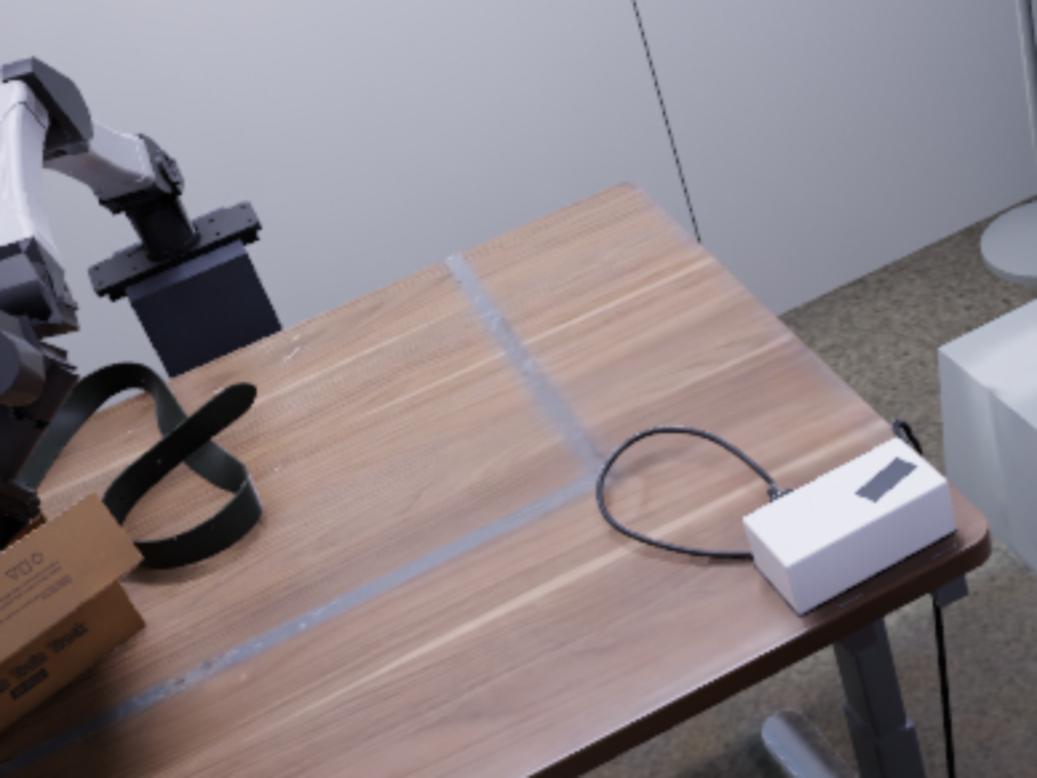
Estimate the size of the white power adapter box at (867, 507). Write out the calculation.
True size ~ 15.4 cm
Edge pixels: (756, 568), (937, 470)
Size in the image = sqrt((937 - 756)**2 + (568 - 470)**2) = 206 px
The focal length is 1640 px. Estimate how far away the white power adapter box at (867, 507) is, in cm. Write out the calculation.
Distance from the camera = focal length * true size / size in the image = 1640 * 15.4 / 206 = 122.6 cm
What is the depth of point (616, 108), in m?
2.717
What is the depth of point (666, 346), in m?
1.526
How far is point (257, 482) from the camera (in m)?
1.504
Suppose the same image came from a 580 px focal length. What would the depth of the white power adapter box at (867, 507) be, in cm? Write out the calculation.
Distance from the camera = focal length * true size / size in the image = 580 * 15.4 / 206 = 43.4 cm
